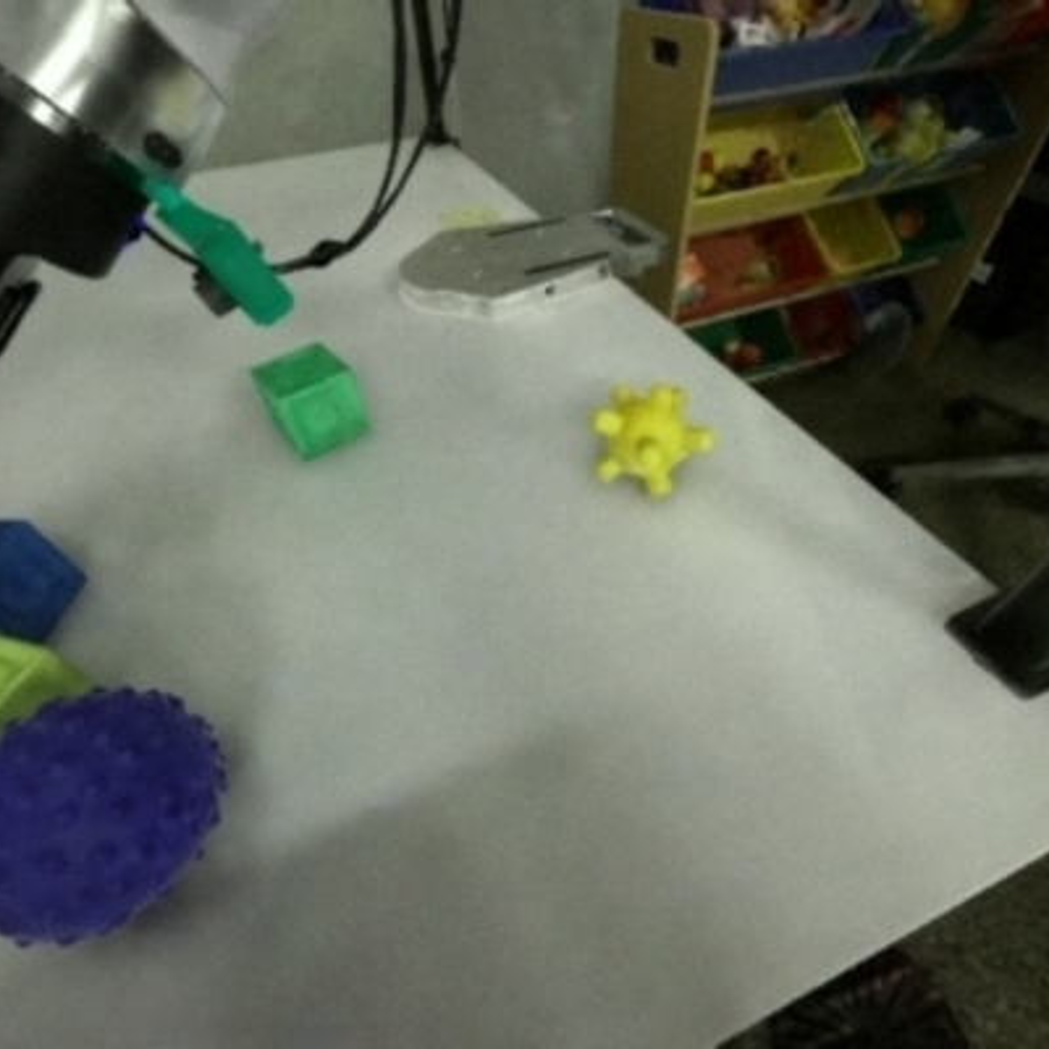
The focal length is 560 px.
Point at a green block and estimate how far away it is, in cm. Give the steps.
Position in the image: (297, 384)
Edge pixels: (291, 353), (338, 446)
Size in the image = sqrt((338 - 291)^2 + (446 - 353)^2) = 104 px
True size: about 7.4 cm
Depth = focal length * true size / size in the image = 560 * 7.4 / 104 = 39.8 cm
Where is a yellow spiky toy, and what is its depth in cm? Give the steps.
Position in the image: (651, 434)
Edge pixels: (604, 479), (686, 392)
Size in the image = sqrt((686 - 604)^2 + (479 - 392)^2) = 120 px
True size: about 7.6 cm
Depth = focal length * true size / size in the image = 560 * 7.6 / 120 = 35.5 cm
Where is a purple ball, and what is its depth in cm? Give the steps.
Position in the image: (72, 788)
Edge pixels: (28, 716), (129, 917)
Size in the image = sqrt((129 - 28)^2 + (917 - 716)^2) = 225 px
True size: about 7.8 cm
Depth = focal length * true size / size in the image = 560 * 7.8 / 225 = 19.4 cm
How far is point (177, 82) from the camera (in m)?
0.22
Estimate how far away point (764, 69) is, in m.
0.91
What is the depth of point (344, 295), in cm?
58.6
